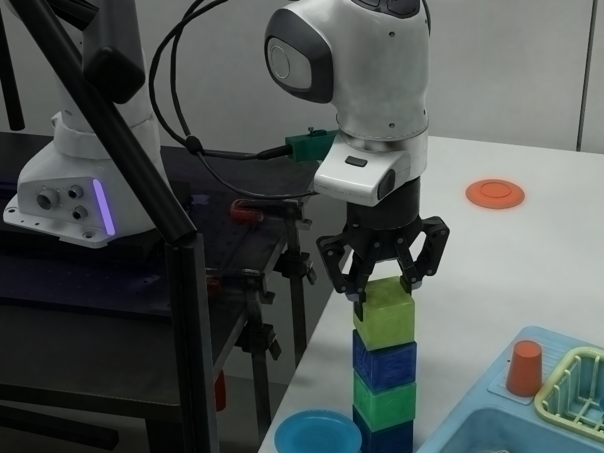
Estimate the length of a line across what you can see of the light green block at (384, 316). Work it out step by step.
True size: about 7.4 cm
Edge pixels: (377, 279), (390, 346)
Size in the image = sqrt((390 - 377)^2 + (346 - 279)^2) = 68 px
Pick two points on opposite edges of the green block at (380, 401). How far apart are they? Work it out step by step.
True size: about 7.5 cm
Edge pixels: (353, 400), (415, 403)
Size in the image = sqrt((415 - 353)^2 + (403 - 400)^2) = 62 px
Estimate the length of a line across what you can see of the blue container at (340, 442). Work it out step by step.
True size: about 9.8 cm
Edge pixels: (274, 439), (361, 439)
Size in the image = 361 - 274 = 87 px
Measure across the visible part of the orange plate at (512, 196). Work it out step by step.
True size: about 9.7 cm
Edge pixels: (465, 194), (524, 194)
Size in the image = 524 - 465 = 59 px
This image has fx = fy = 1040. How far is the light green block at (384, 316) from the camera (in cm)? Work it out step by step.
Depth = focal length * true size / size in the image = 1040 * 7.4 / 68 = 113.2 cm
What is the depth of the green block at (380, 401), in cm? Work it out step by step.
Depth = focal length * true size / size in the image = 1040 * 7.5 / 62 = 125.8 cm
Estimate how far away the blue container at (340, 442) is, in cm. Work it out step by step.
Depth = focal length * true size / size in the image = 1040 * 9.8 / 87 = 117.1 cm
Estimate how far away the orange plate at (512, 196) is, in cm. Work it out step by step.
Depth = focal length * true size / size in the image = 1040 * 9.7 / 59 = 171.0 cm
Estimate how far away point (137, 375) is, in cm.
116.7
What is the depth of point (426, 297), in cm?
149.2
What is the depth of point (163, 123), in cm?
105.2
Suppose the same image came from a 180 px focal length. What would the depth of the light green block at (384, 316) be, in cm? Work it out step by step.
Depth = focal length * true size / size in the image = 180 * 7.4 / 68 = 19.6 cm
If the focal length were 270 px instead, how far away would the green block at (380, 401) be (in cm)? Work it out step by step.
Depth = focal length * true size / size in the image = 270 * 7.5 / 62 = 32.7 cm
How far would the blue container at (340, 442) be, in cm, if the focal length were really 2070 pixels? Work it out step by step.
Depth = focal length * true size / size in the image = 2070 * 9.8 / 87 = 233.2 cm
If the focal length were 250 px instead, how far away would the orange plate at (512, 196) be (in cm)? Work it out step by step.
Depth = focal length * true size / size in the image = 250 * 9.7 / 59 = 41.1 cm
